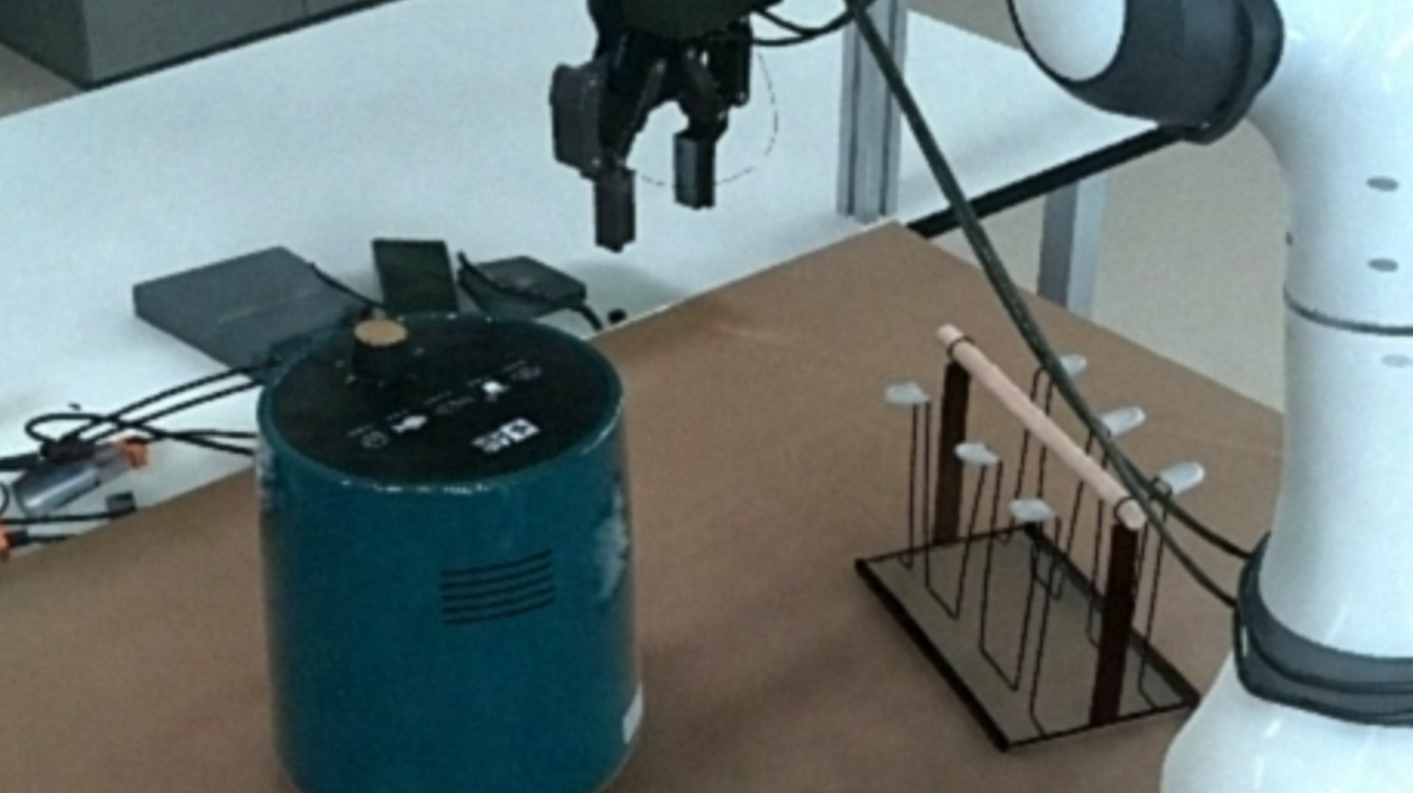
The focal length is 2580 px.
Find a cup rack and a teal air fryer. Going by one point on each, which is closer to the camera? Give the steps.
Cup rack: pixel (1072, 640), depth: about 171.5 cm
Teal air fryer: pixel (464, 717), depth: about 149.0 cm
Compare the depths: 149.0 < 171.5
Answer: teal air fryer
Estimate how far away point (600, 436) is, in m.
1.46
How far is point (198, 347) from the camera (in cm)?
214.0
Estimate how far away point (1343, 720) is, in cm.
96.6
